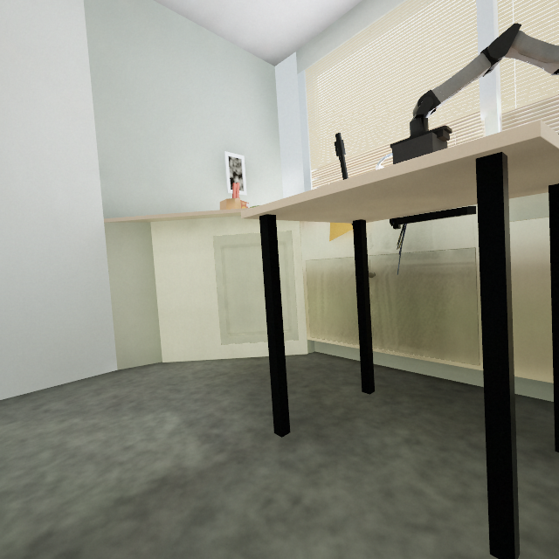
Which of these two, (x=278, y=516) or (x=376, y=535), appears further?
(x=278, y=516)

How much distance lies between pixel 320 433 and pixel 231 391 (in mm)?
550

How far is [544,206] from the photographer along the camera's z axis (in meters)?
1.083

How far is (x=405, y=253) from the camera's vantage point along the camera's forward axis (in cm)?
146.0

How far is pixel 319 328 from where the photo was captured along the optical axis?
6.214 ft

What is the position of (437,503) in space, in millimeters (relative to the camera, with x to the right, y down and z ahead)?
(371, 527, 723)

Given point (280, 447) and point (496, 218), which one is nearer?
point (496, 218)

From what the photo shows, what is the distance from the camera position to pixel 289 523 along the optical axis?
694mm

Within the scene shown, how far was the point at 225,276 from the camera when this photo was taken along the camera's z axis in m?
1.976

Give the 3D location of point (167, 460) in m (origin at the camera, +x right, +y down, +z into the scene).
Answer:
(-0.349, 0.564, 0.956)

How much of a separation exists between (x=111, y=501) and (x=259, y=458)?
1.319 feet

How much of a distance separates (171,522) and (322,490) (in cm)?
37.1

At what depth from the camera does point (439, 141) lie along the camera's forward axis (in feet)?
3.475

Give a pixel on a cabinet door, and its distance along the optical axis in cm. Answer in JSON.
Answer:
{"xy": [435, 286], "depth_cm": 137.3}

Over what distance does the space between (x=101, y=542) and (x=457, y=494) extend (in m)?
0.827

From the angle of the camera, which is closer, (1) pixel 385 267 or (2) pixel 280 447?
(2) pixel 280 447

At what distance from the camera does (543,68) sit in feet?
3.449

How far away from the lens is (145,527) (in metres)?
0.711
